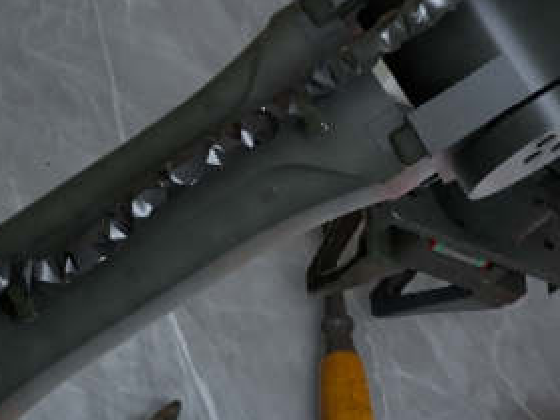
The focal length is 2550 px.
- Depth reading at the spot at pixel (451, 0) in cm?
- Looks like 74.0 cm.
- What is the distance between the camera and the spot at pixel (503, 245) in cm?
- Approximately 109.8 cm.
- Tell me if the spot at pixel (535, 206) is farther away than the spot at pixel (56, 329).
- Yes.
- what's the gap in depth from the spot at pixel (90, 345) to the spot at pixel (553, 249)
[cm]
- Estimated 34.2 cm.
- How far is the spot at pixel (88, 397) from where the picture was taken in cm?
- That's 107.2 cm.
- Roughly how far is the spot at pixel (451, 0) from the spot at pixel (553, 249) in the actual scene in cm?
- Roughly 39.2 cm in a straight line.
